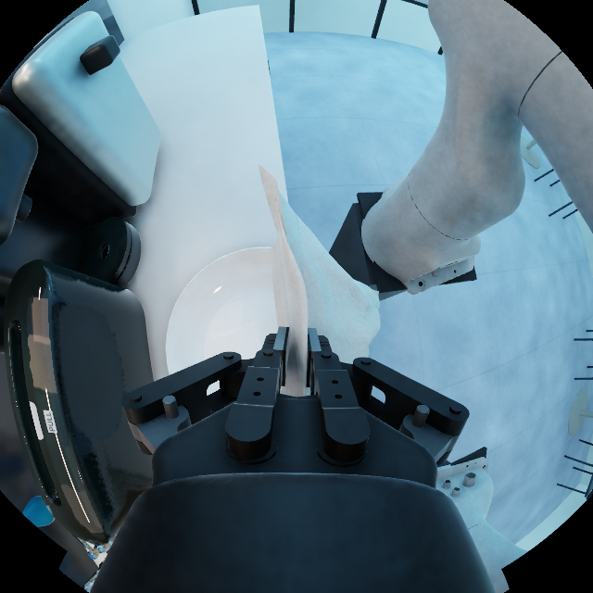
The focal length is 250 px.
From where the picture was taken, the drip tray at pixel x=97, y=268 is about 293 mm away.
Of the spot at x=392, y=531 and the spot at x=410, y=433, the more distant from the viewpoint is the spot at x=410, y=433.
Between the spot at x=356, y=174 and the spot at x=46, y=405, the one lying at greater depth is the spot at x=356, y=174.
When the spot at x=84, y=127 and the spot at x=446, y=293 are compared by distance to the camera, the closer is the spot at x=84, y=127.
